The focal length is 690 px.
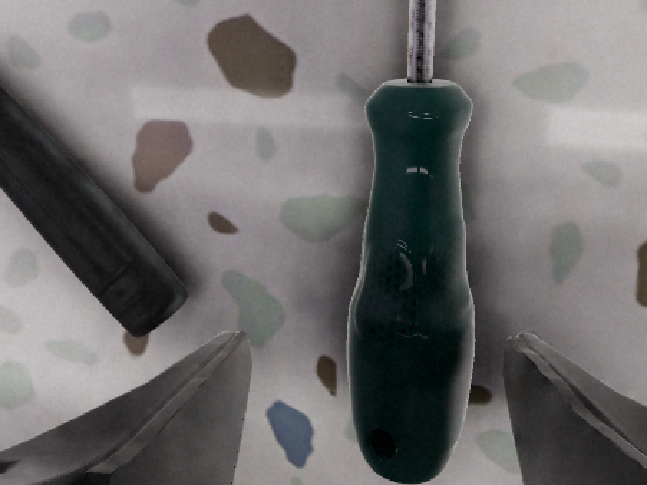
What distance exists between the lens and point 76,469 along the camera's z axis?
73 mm

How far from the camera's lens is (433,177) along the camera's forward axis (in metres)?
0.129

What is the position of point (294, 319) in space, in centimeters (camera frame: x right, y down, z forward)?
(-0.7, 1.9, 17.3)

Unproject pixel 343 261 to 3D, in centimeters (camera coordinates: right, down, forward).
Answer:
(0.5, 0.5, 16.3)

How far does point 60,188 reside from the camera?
16.1 cm

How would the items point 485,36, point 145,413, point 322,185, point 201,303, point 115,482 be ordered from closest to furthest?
point 115,482
point 145,413
point 485,36
point 322,185
point 201,303

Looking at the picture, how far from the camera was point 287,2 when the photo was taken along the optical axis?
0.469ft

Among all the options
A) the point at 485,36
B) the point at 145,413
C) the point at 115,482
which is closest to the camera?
the point at 115,482

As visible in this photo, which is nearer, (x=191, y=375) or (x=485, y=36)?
(x=191, y=375)

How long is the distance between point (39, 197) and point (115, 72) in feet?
0.111

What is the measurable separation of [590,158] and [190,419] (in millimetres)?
92

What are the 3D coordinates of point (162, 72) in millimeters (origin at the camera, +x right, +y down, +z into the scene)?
(-36, -38, 157)

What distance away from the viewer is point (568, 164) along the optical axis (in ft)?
0.458

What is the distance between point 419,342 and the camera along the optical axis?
0.135m

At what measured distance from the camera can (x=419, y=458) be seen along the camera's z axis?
146mm

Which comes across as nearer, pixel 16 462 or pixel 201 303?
pixel 16 462

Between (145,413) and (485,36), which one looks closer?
(145,413)

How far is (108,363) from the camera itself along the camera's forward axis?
0.197m

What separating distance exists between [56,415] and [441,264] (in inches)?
5.42

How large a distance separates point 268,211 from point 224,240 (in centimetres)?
1.5

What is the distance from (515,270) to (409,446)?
0.045 metres

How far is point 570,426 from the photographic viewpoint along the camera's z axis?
0.332 ft

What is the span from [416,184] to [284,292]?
54 millimetres
